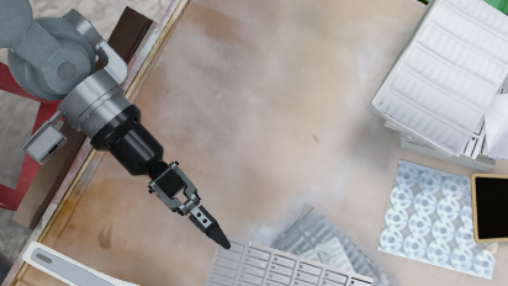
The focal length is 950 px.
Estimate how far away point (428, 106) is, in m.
1.164
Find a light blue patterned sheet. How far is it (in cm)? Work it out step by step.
Pixel: (429, 220)
Edge pixels: (433, 265), (457, 174)
Apparent size = sqrt((457 - 433)^2 + (265 - 174)^2) = 94 px
Physical size: about 12.5 cm
Distance = focal length * physical size / apparent size = 950 * 12.5 / 94 = 126.3 cm
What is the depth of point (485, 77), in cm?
118.2
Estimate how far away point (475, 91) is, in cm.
117.6
